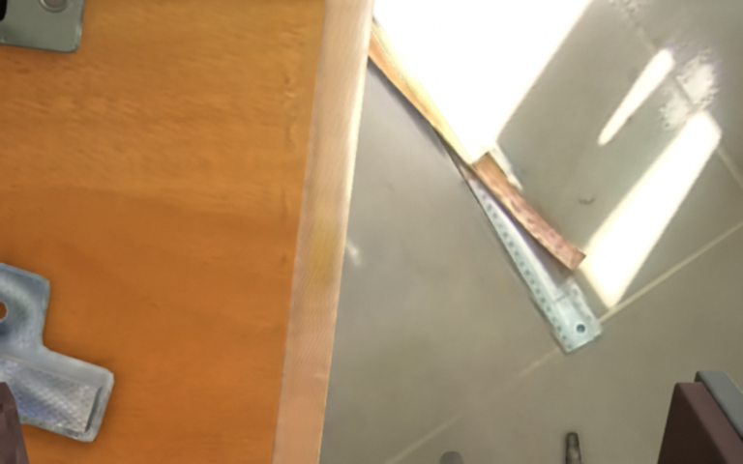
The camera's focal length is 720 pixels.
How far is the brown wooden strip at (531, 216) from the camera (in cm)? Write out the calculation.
Real size: about 13.5 cm
Edges: (478, 158), (578, 266)
Size in the image = sqrt((578 - 478)^2 + (266 - 158)^2) = 147 px
Distance = focal length * real size / size in the image = 720 * 13.5 / 147 = 66.1 cm
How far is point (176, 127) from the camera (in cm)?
18.4
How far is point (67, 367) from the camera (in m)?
0.185
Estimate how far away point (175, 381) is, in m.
0.188
